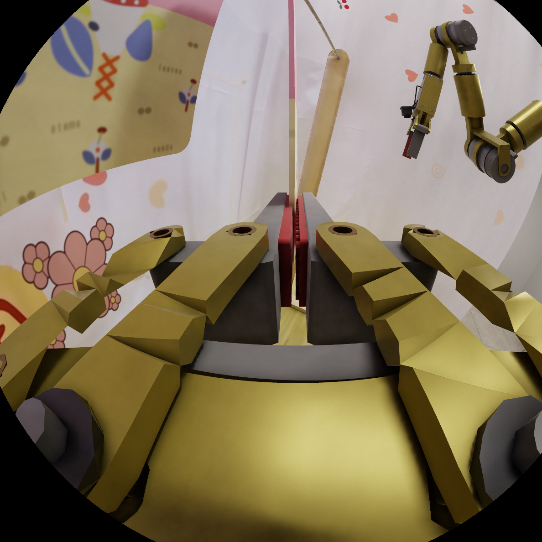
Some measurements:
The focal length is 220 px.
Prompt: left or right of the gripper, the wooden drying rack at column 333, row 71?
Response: Right

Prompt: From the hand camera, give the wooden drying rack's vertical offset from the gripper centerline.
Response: Up by 0.146 m

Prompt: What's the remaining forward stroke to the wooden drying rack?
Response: 0.199 m

